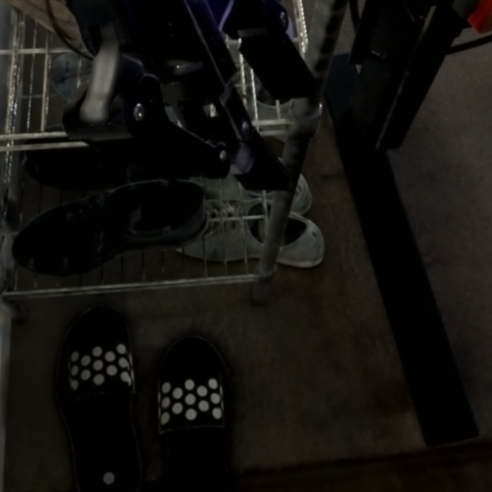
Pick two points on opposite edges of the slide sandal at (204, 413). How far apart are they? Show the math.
Physical size: about 10.7 cm
Endpoints: (158, 413), (231, 413)
Apparent size = 231 - 158 = 73 px
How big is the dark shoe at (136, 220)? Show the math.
Physical size: about 27.8 cm
Endpoints: (12, 255), (204, 202)
Apparent size = sqrt((204 - 12)^2 + (255 - 202)^2) = 199 px
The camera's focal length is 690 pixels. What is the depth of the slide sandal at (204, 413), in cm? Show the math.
Distance = focal length * physical size / apparent size = 690 * 10.7 / 73 = 101.1 cm
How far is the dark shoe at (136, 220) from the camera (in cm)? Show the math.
Distance = focal length * physical size / apparent size = 690 * 27.8 / 199 = 96.4 cm
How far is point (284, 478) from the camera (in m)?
1.015
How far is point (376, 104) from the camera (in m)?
1.083
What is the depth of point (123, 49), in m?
0.220
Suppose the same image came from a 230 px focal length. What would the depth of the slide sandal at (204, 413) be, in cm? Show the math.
Distance = focal length * physical size / apparent size = 230 * 10.7 / 73 = 33.7 cm
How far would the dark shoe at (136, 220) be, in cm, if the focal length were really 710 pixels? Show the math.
Distance = focal length * physical size / apparent size = 710 * 27.8 / 199 = 99.2 cm
